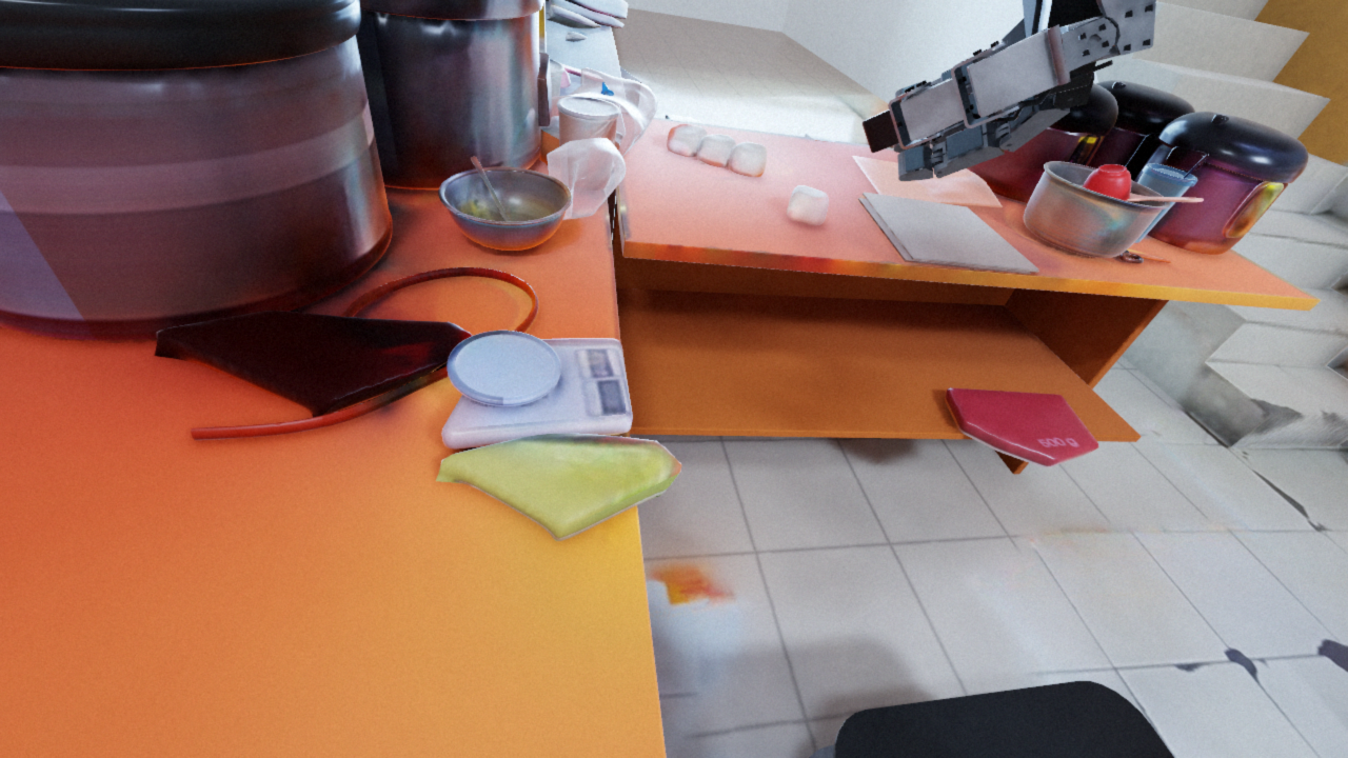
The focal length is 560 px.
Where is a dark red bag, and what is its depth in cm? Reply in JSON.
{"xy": [299, 365], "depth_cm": 57.0}
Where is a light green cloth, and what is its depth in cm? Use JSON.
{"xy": [601, 483], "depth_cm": 52.5}
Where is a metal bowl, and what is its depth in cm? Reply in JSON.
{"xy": [534, 201], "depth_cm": 94.0}
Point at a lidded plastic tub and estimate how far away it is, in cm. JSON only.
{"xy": [586, 131], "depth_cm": 100.1}
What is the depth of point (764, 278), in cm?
175.6
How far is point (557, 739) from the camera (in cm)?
38.6
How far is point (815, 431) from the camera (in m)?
1.308
